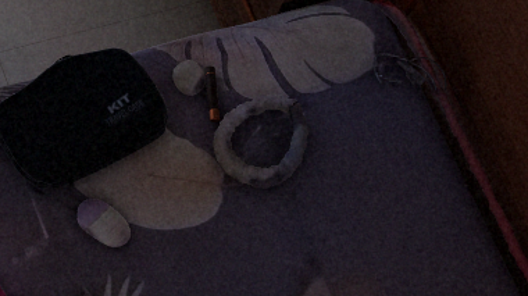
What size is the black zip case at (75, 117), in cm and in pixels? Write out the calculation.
Actual size ≈ 26.5 cm
Edge pixels: (8, 156), (148, 76)
Apparent size = √((148 − 8)² + (156 − 76)²) = 161 px
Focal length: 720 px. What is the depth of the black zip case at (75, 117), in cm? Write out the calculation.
Depth = focal length × actual size ÷ apparent size = 720 × 26.5 ÷ 161 = 118.5 cm
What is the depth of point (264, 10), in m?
1.550
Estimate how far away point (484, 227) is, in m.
1.344
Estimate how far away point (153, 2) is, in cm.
184.9
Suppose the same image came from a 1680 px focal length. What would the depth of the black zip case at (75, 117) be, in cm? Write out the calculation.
Depth = focal length × actual size ÷ apparent size = 1680 × 26.5 ÷ 161 = 276.5 cm
